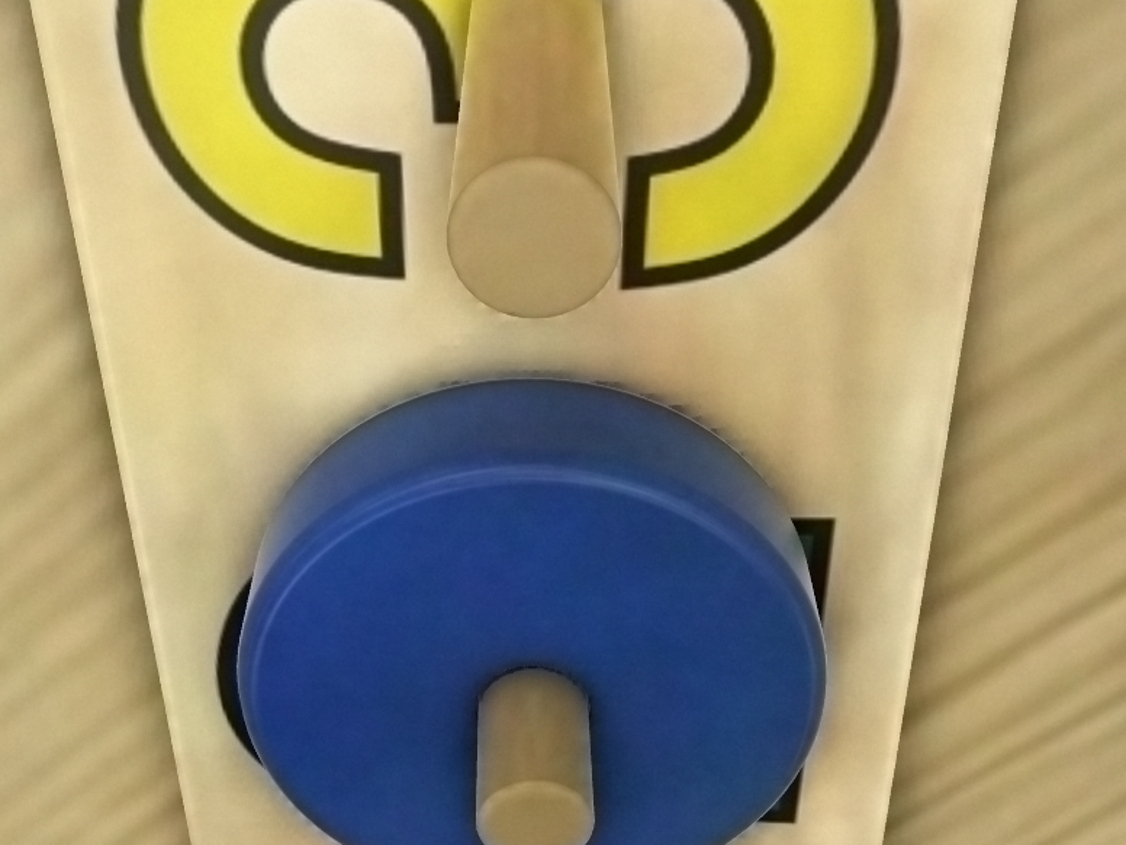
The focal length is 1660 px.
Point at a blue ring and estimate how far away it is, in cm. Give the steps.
Position in the image: (404, 585)
Opposite edges: (239, 638), (824, 638)
Size in pixels = 824 - 239 = 585 px
Physical size ≈ 3.6 cm
Distance from the camera = focal length · physical size / size in pixels = 1660 · 3.6 / 585 = 10.2 cm
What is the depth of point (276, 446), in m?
0.106
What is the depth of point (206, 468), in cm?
10.6
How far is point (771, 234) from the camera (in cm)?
9.7
